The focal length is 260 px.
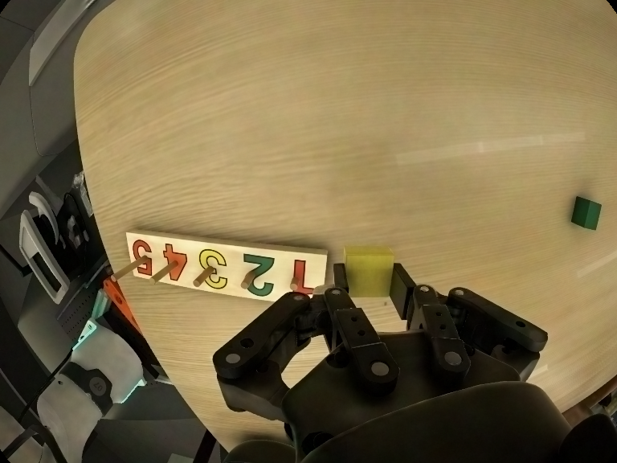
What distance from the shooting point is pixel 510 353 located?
7.7 centimetres

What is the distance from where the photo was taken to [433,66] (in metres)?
0.171

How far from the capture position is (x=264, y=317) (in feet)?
0.333

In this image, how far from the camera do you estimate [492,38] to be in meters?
0.151

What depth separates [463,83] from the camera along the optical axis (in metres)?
0.172

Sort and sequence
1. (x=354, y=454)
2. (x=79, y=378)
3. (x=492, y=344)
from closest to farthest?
(x=354, y=454) < (x=492, y=344) < (x=79, y=378)

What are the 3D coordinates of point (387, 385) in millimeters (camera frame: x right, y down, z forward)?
(22, 43, 62)

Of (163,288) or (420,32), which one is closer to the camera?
(420,32)

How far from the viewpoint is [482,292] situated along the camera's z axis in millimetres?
230

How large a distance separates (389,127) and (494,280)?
0.192 m

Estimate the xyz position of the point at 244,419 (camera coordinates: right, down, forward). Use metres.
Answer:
(-0.103, 0.303, 0.336)

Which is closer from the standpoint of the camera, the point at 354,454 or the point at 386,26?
the point at 354,454

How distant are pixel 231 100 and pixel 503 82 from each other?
0.249 m

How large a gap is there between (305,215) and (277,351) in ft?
0.469

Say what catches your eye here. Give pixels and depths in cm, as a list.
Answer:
- yellow block (365, 260): 15.5 cm
- wooden peg board (288, 264): 22.5 cm
- green block (587, 217): 16.6 cm

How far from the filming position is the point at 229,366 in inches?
2.89

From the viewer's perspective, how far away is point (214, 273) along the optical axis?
235mm

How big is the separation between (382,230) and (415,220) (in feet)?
0.104
